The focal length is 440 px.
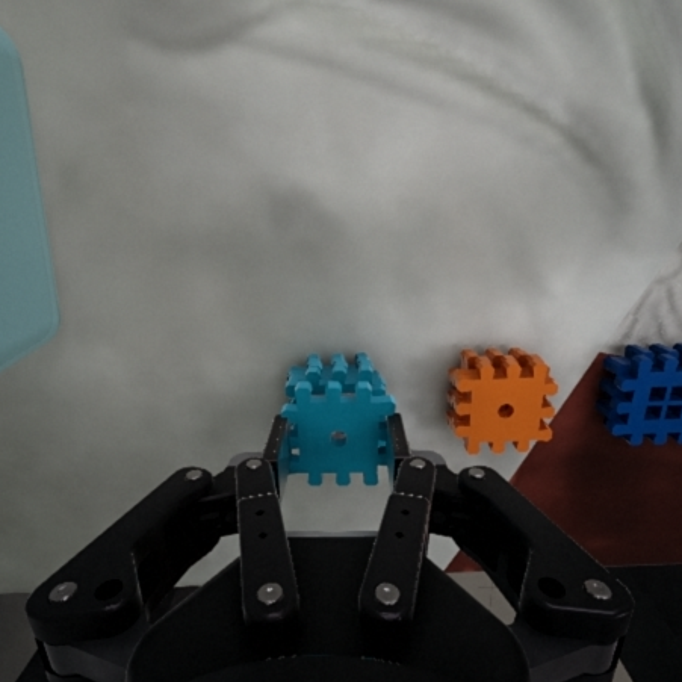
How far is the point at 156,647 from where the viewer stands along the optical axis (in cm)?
8.9

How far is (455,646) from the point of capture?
88mm

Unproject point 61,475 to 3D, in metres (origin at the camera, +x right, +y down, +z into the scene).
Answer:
(-0.163, 0.079, 0.257)

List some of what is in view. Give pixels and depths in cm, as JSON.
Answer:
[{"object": "orange block", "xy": [484, 392], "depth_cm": 21.0}, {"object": "blue block", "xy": [663, 374], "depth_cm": 21.4}, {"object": "teal block", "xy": [328, 415], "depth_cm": 18.5}]

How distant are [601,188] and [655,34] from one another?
60 millimetres

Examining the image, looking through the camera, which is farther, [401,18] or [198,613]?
[401,18]

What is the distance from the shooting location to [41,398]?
0.242 m

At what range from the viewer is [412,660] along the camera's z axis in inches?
3.37

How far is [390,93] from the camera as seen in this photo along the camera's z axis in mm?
195

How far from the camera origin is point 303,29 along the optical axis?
188mm

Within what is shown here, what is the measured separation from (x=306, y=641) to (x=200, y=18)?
22.2cm

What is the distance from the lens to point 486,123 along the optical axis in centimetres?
19.8

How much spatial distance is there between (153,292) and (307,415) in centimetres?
10.3

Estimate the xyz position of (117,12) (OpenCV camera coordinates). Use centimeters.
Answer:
(-9.0, -13.2, 18.7)

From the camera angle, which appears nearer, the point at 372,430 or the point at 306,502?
the point at 372,430

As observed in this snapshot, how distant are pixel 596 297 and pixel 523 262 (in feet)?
0.140

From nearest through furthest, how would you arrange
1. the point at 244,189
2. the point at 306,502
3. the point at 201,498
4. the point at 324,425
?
1. the point at 201,498
2. the point at 324,425
3. the point at 244,189
4. the point at 306,502

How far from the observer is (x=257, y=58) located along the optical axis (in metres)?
0.191
